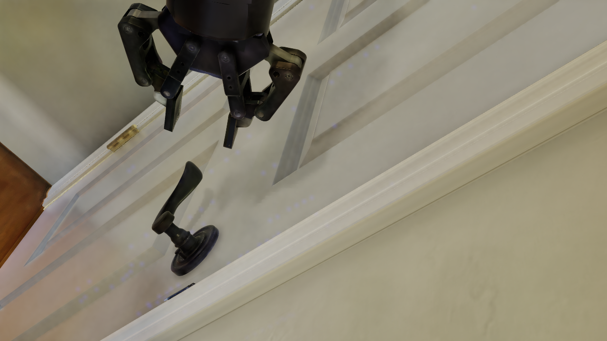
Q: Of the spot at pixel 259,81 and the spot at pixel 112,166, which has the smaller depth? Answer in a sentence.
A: The nearer one is the spot at pixel 259,81.
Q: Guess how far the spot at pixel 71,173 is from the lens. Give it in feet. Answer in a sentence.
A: It's roughly 5.7 feet from the lens.
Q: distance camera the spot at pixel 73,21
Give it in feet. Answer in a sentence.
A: The depth is 4.9 feet.
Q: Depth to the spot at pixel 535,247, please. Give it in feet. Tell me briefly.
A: Estimated at 1.2 feet.
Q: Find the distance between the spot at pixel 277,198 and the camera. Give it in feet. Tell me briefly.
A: Somewhere near 2.2 feet.
